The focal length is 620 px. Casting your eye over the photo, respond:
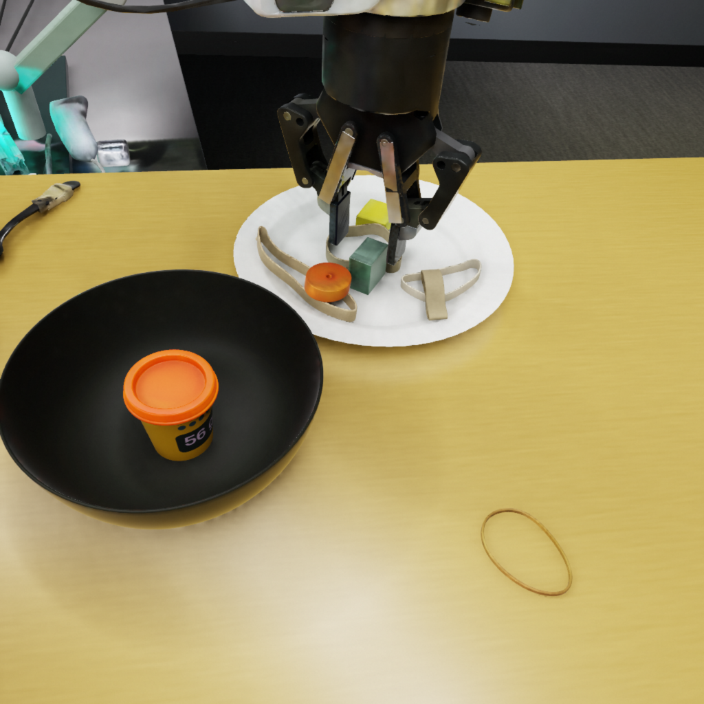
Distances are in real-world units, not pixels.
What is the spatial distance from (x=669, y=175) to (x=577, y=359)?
1.038 feet

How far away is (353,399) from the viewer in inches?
16.74

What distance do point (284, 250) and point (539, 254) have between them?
223 millimetres

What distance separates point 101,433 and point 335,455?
14.5 cm

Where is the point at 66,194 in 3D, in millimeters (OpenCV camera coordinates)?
(-255, -141, 556)

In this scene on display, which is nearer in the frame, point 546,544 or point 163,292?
point 546,544

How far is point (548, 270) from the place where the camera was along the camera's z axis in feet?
1.749

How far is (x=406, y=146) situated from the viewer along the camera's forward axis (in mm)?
397

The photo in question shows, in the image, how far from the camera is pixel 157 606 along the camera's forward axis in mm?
324

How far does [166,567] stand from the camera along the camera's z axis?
33.8cm

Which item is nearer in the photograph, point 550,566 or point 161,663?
point 161,663

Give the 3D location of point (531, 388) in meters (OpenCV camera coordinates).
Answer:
(0.127, 0.026, 0.441)

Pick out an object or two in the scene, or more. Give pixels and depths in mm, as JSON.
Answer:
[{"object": "wide rubber band", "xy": [429, 284], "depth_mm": 484}, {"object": "teal block", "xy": [366, 278], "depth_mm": 481}]

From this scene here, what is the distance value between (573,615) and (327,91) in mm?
329

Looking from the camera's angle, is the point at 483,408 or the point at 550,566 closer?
the point at 550,566

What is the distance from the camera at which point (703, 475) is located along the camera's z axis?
1.312 ft

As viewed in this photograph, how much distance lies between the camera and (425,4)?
0.319m

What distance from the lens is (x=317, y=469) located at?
0.386 metres
